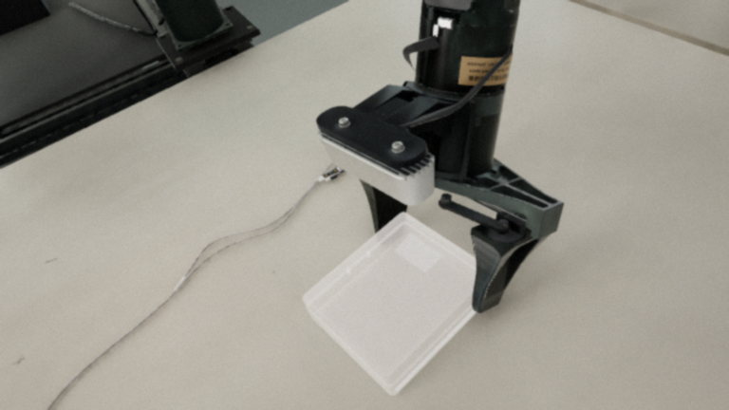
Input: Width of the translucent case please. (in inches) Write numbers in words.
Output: Four inches
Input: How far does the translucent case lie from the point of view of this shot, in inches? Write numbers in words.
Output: Fourteen inches
